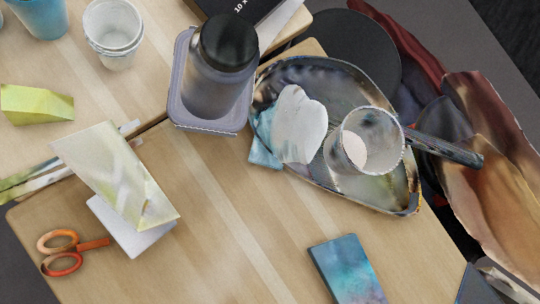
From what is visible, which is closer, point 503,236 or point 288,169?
point 288,169

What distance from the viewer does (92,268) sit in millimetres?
663

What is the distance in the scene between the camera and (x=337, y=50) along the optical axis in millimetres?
1061

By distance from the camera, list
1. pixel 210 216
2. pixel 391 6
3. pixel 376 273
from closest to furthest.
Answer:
pixel 210 216, pixel 376 273, pixel 391 6

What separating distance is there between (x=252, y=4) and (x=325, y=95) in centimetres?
20.5

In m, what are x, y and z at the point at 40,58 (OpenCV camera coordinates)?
(-0.361, -0.146, 0.703)

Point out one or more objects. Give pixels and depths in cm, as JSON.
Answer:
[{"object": "yellow wedge block", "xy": [24, 101], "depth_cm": 62.5}, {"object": "blue rectangular slab", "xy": [334, 260], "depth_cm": 74.2}, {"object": "white cup", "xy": [97, 22], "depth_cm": 66.2}, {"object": "white box", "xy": [123, 180], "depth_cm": 50.2}]

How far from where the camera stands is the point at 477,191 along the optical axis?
3.417 feet

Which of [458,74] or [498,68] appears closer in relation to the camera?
[458,74]

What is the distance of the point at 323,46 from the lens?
1.054 metres

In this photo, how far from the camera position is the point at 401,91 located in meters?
1.163

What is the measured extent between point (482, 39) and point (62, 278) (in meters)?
2.168

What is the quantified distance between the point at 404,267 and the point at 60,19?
69.3 centimetres

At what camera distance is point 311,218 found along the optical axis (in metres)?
0.768

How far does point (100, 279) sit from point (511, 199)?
919 mm

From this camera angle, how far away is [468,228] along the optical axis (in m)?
1.034

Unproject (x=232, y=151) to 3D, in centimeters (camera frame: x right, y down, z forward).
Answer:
(-6.3, -0.1, 75.5)

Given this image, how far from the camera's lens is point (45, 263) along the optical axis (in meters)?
0.637
